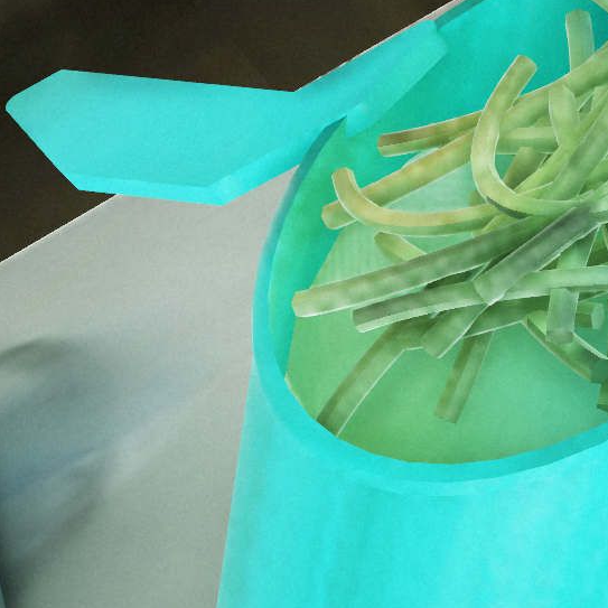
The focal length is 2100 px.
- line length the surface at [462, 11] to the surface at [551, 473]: 13.4 centimetres.
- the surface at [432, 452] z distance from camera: 43.1 centimetres.
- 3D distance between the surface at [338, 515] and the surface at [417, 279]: 5.1 centimetres.
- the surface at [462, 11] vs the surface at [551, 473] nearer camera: The surface at [551, 473].
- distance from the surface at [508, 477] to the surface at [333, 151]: 11.9 centimetres.
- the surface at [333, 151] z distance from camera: 48.0 centimetres.
